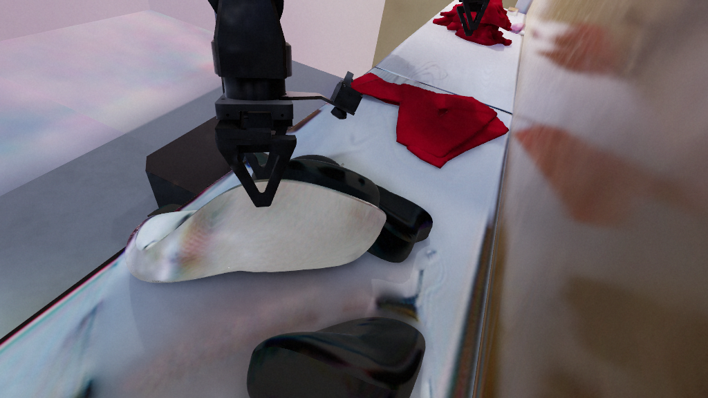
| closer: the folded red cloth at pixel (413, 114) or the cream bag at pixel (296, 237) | The cream bag. |
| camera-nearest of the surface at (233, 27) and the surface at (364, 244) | The surface at (233, 27). |
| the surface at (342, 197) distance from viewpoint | 0.367 m. |
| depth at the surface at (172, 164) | 1.260 m. |
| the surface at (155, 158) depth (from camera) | 1.269 m. |
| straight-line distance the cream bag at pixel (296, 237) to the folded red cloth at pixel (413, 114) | 0.489 m. |
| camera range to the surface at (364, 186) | 0.411 m. |
